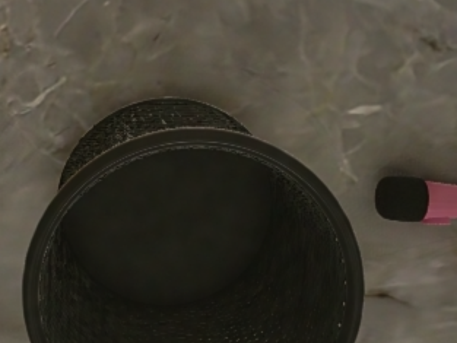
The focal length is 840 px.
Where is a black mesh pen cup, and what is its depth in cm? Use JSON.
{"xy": [178, 207], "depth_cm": 31.0}
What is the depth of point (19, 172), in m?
0.309
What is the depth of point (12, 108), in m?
0.304
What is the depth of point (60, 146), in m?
0.307
